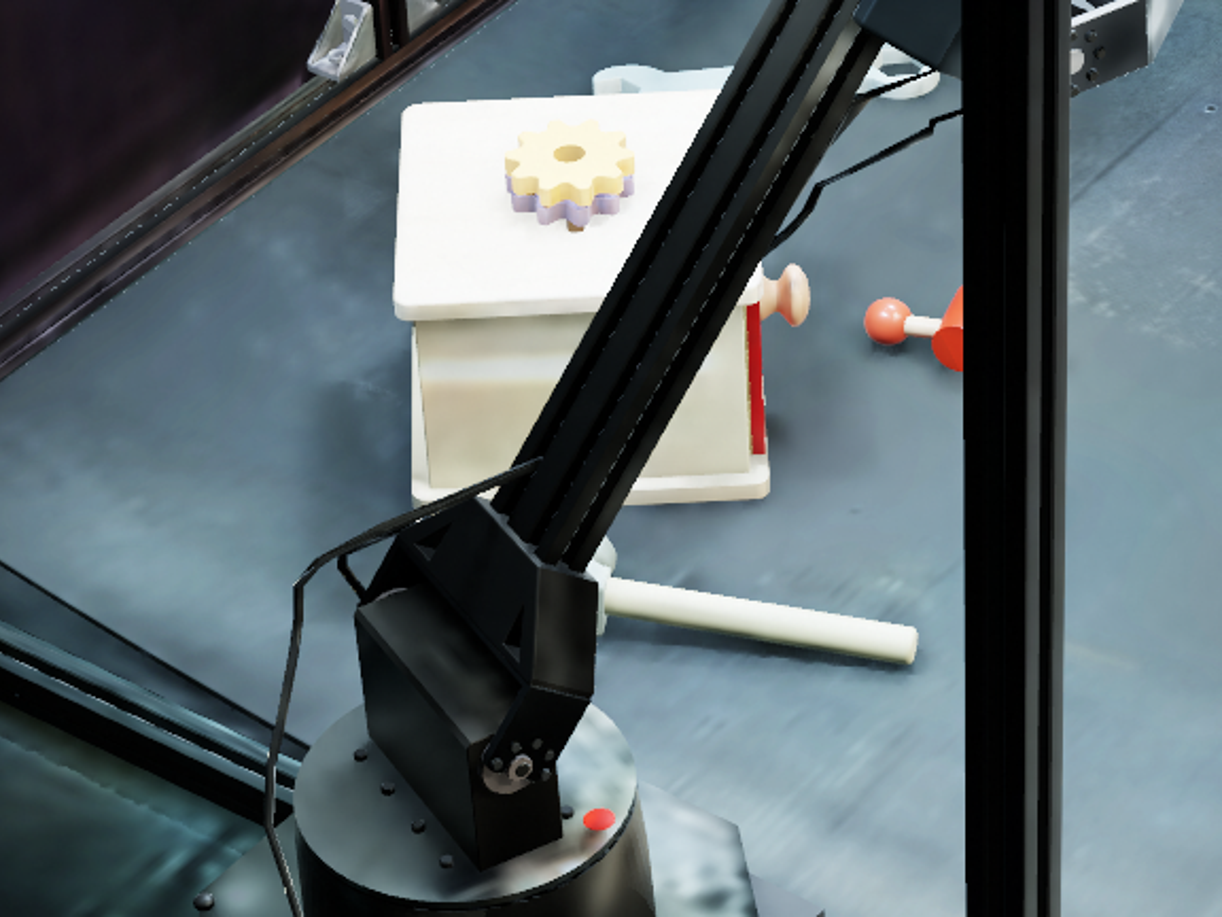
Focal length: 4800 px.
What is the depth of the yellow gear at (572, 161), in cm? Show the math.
Physical size ~ 5.4 cm
Edges: (505, 165), (634, 159)
Apparent size = sqrt((634 - 505)**2 + (165 - 159)**2) = 129 px
Depth = focal length * physical size / apparent size = 4800 * 5.4 / 129 = 200.9 cm
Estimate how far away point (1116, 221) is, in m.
2.154
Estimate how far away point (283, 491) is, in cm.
203.3
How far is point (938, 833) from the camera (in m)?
1.835
